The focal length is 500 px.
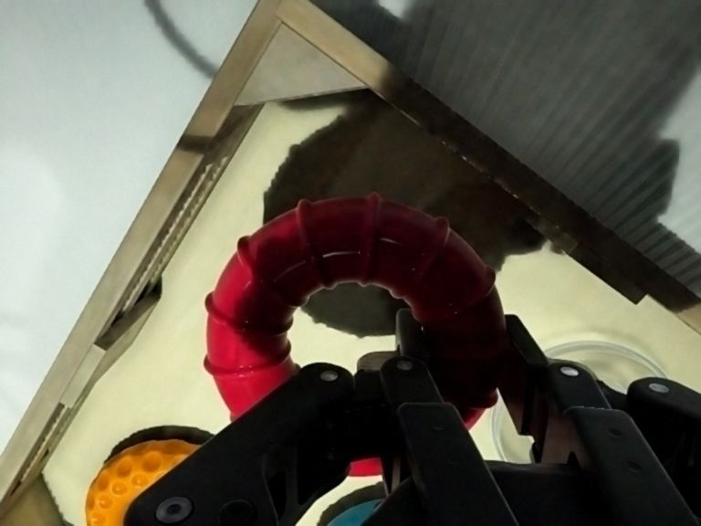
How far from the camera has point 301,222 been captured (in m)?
0.136

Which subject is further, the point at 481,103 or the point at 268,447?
the point at 481,103

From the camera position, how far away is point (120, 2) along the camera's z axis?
19.3cm

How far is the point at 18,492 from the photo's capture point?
0.234 m

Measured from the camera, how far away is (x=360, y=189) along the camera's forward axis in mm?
210

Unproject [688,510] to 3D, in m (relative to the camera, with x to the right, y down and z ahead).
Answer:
(0.050, 0.037, 0.074)

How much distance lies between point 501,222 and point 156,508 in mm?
173

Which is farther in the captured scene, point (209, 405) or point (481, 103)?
point (209, 405)

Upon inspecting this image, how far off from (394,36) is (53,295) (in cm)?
19.1

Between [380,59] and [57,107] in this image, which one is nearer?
[380,59]

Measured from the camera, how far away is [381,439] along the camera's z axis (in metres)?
0.120

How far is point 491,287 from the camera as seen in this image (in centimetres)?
14.1

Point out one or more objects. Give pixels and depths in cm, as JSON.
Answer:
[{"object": "red donut toy", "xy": [341, 243], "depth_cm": 13.5}]

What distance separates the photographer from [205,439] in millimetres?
253

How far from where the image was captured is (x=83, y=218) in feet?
0.726

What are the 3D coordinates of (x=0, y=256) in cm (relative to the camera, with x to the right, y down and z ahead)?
(-16.0, -0.3, 22.9)

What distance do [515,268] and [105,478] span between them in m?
0.216

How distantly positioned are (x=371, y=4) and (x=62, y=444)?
0.256 metres
